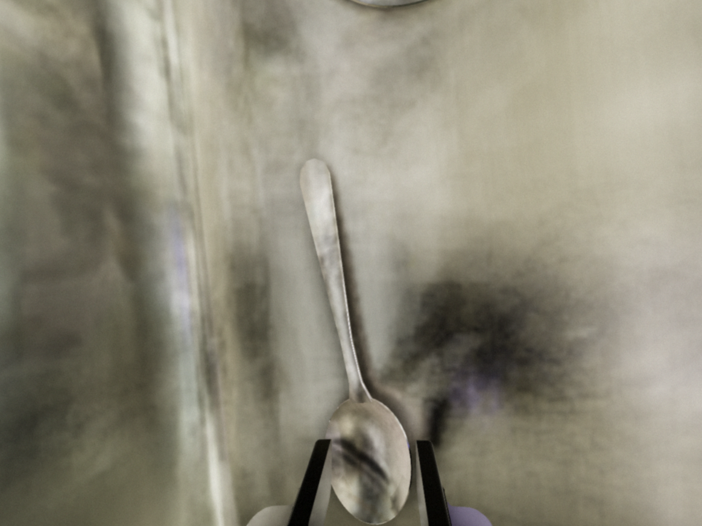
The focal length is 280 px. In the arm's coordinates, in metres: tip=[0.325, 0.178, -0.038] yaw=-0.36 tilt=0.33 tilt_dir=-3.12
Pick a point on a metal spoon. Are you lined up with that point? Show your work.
Metal spoon: at (383, 472)
Spot straight below the gripper: (380, 440)
Gap right in the image ≈ 0.003 m
Gap up in the image ≈ -0.011 m
Image right, in the arm's axes = (cos(yaw), sin(yaw)) = (cos(-0.36), sin(-0.36)) = (0.936, -0.352)
Image up, in the arm's axes = (-sin(yaw), cos(yaw)) = (0.352, 0.936)
Move = gap right × image right + gap up × image up = 0.003 × (0.936, -0.352) + (-0.011) × (0.352, 0.936) = (-0.001, -0.011) m
New position = tip + move = (0.325, 0.178) + (-0.001, -0.011) = (0.324, 0.167) m
Distance to move = √((-0.001)² + (-0.011)²) = 0.011 m
Lined up (within 0.02 m)? 0.011 < 0.02, so yes
